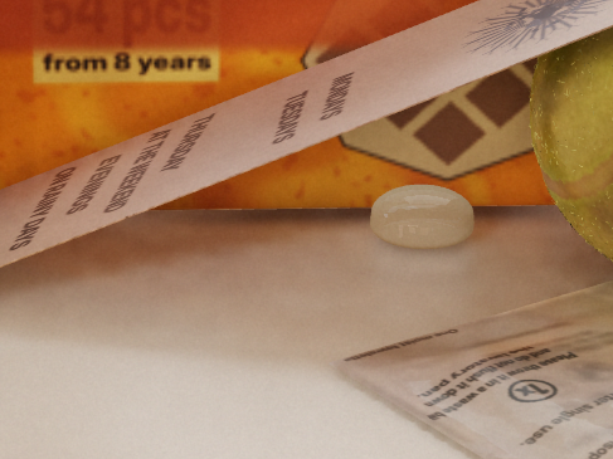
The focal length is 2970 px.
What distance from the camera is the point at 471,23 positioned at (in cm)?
53.1

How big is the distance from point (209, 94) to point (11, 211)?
4.6 cm

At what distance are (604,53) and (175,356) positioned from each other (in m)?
0.090

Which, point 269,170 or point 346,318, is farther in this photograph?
point 269,170

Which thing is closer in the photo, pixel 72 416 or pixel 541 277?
pixel 72 416

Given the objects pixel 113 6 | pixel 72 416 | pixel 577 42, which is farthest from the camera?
pixel 113 6

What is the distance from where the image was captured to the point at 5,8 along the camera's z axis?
550mm

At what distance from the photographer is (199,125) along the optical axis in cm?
54.3

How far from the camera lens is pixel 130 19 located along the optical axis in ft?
1.815

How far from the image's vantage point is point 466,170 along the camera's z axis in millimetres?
570

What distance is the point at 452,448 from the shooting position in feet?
1.546

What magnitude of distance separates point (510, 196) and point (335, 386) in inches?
3.65

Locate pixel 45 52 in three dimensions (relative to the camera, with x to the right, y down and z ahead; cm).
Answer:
(-4.8, -3.3, 55.4)

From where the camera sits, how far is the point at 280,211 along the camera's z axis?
573 millimetres

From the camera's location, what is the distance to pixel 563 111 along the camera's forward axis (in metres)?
0.515

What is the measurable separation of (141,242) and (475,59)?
82 millimetres

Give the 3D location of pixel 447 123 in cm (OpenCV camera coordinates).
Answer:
(2.7, -2.0, 56.7)
